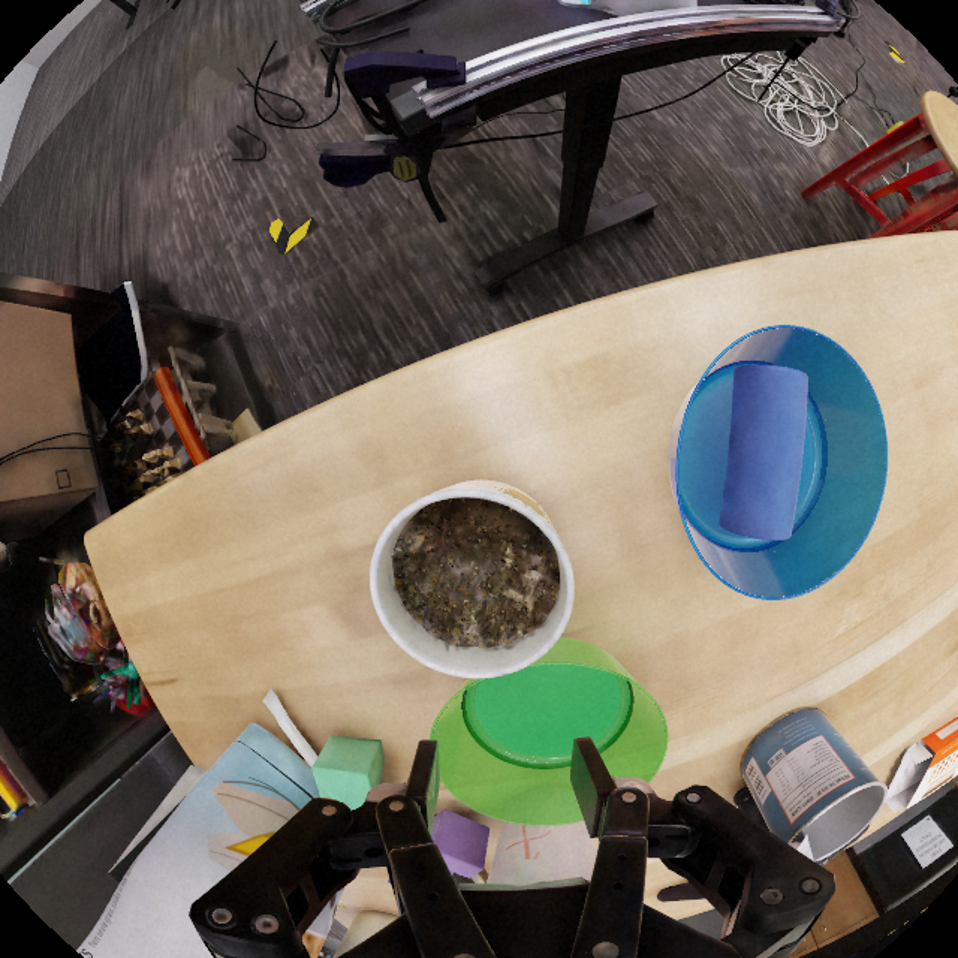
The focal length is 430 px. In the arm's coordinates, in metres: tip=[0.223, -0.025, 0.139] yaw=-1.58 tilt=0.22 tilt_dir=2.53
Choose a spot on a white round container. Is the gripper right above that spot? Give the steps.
White round container: at (415, 644)
Where the gripper would land: (515, 653)
Error right in the image ≈ -0.041 m
Error up in the image ≈ 0.030 m
Image right, in the arm's axes = (cos(yaw), sin(yaw)) = (cos(-1.58), sin(-1.58)) = (-0.009, -1.000)
Image up, in the arm's axes = (-sin(yaw), cos(yaw)) = (1.000, -0.009)
Move = error right × image right + error up × image up = -0.041 × (-0.009, -1.000) + 0.030 × (1.000, -0.009) = (0.030, 0.041) m
Target = tip + move = (0.223, -0.025) + (0.030, 0.041) = (0.253, 0.016) m
Length of the move = √(0.030² + 0.041²) = 0.051 m
Lined up (within 0.02 m)? 0.051 ≥ 0.02, so no
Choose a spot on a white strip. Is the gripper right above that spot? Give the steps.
White strip: at (268, 701)
Where the gripper would land: (515, 653)
Error right in the image ≈ -0.167 m
Error up in the image ≈ -0.063 m
Image right, in the arm's axes = (cos(yaw), sin(yaw)) = (cos(-1.58), sin(-1.58)) = (-0.009, -1.000)
Image up, in the arm's axes = (-sin(yaw), cos(yaw)) = (1.000, -0.009)
Move = error right × image right + error up × image up = -0.167 × (-0.009, -1.000) + (-0.063) × (1.000, -0.009) = (-0.061, 0.168) m
Target = tip + move = (0.223, -0.025) + (-0.061, 0.168) = (0.162, 0.143) m
Length of the move = √((-0.061)² + 0.168²) = 0.179 m
Lined up (within 0.02 m)? 0.179 ≥ 0.02, so no
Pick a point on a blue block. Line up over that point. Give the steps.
Blue block: at (774, 452)
Where the gripper would land: (515, 653)
Error right in the image ≈ 0.112 m
Error up in the image ≈ 0.113 m
Image right, in the arm's axes = (cos(yaw), sin(yaw)) = (cos(-1.58), sin(-1.58)) = (-0.009, -1.000)
Image up, in the arm's axes = (-sin(yaw), cos(yaw)) = (1.000, -0.009)
Move = error right × image right + error up × image up = 0.112 × (-0.009, -1.000) + 0.113 × (1.000, -0.009) = (0.112, -0.113) m
Target = tip + move = (0.223, -0.025) + (0.112, -0.113) = (0.335, -0.138) m
Length of the move = √(0.112² + (-0.113)²) = 0.159 m
Already lined up (within 0.02 m)? 0.159 ≥ 0.02, so no
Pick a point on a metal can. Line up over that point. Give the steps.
Metal can: at (812, 759)
Where the gripper would land: (515, 653)
Error right in the image ≈ 0.184 m
Error up in the image ≈ -0.063 m
Image right, in the arm's axes = (cos(yaw), sin(yaw)) = (cos(-1.58), sin(-1.58)) = (-0.009, -1.000)
Image up, in the arm's axes = (-sin(yaw), cos(yaw)) = (1.000, -0.009)
Move = error right × image right + error up × image up = 0.184 × (-0.009, -1.000) + (-0.063) × (1.000, -0.009) = (-0.065, -0.183) m
Target = tip + move = (0.223, -0.025) + (-0.065, -0.183) = (0.158, -0.208) m
Length of the move = √((-0.065)² + (-0.183)²) = 0.194 m
Already lined up (within 0.02 m)? 0.194 ≥ 0.02, so no
